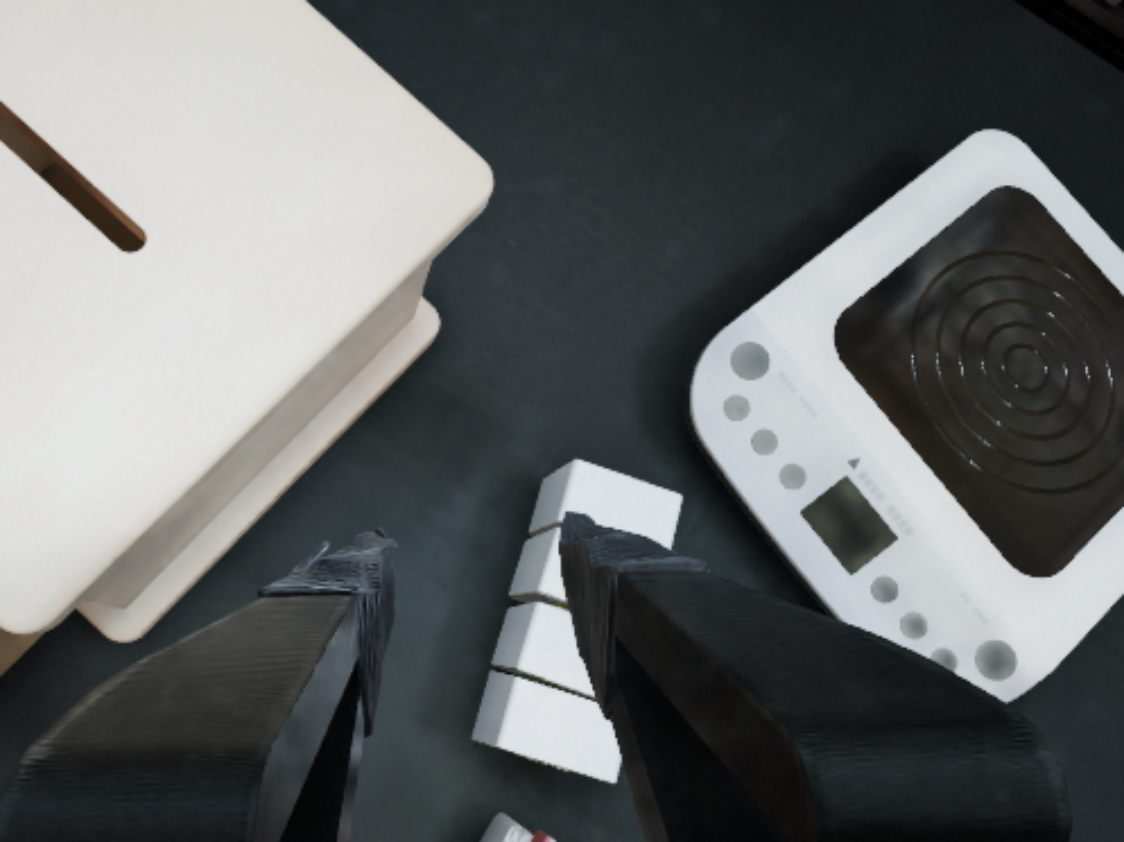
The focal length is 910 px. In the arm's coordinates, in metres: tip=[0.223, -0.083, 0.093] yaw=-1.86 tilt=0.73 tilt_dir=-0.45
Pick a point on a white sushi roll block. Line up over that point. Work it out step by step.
White sushi roll block: pixel (532, 723)
Going straight down, the gripper lands at: (383, 597)
Gap right in the picture ≈ 0.040 m
Gap up in the picture ≈ -0.038 m
Picture right, in the arm's axes = (cos(yaw), sin(yaw)) = (cos(-1.86), sin(-1.86)) = (-0.285, -0.958)
Picture up, in the arm's axes = (-sin(yaw), cos(yaw)) = (0.958, -0.285)
Move = gap right × picture right + gap up × picture up = 0.040 × (-0.285, -0.958) + (-0.038) × (0.958, -0.285) = (-0.048, -0.027) m
New position = tip + move = (0.223, -0.083) + (-0.048, -0.027) = (0.175, -0.110) m
Distance to move = √((-0.048)² + (-0.027)²) = 0.055 m
Lined up to begin with (within 0.02 m)? 0.055 ≥ 0.02, so no
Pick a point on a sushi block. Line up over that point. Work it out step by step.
Sushi block: pixel (503, 834)
Going straight down, the gripper lands at: (383, 597)
Gap right in the picture ≈ 0.034 m
Gap up in the picture ≈ -0.071 m
Picture right, in the arm's axes = (cos(yaw), sin(yaw)) = (cos(-1.86), sin(-1.86)) = (-0.285, -0.958)
Picture up, in the arm's axes = (-sin(yaw), cos(yaw)) = (0.958, -0.285)
Move = gap right × picture right + gap up × picture up = 0.034 × (-0.285, -0.958) + (-0.071) × (0.958, -0.285) = (-0.078, -0.012) m
New position = tip + move = (0.223, -0.083) + (-0.078, -0.012) = (0.145, -0.095) m
Distance to move = √((-0.078)² + (-0.012)²) = 0.079 m
Lined up to begin with (within 0.02 m)? 0.079 ≥ 0.02, so no
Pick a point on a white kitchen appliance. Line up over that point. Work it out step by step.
White kitchen appliance: pixel (937, 480)
Going straight down, the gripper lands at: (383, 597)
Gap right in the picture ≈ 0.184 m
Gap up in the picture ≈ 0.033 m
Picture right, in the arm's axes = (cos(yaw), sin(yaw)) = (cos(-1.86), sin(-1.86)) = (-0.285, -0.958)
Picture up, in the arm's axes = (-sin(yaw), cos(yaw)) = (0.958, -0.285)
Move = gap right × picture right + gap up × picture up = 0.184 × (-0.285, -0.958) + 0.033 × (0.958, -0.285) = (-0.021, -0.186) m
New position = tip + move = (0.223, -0.083) + (-0.021, -0.186) = (0.202, -0.269) m
Distance to move = √((-0.021)² + (-0.186)²) = 0.187 m
Lined up to begin with (within 0.02 m)? 0.187 ≥ 0.02, so no
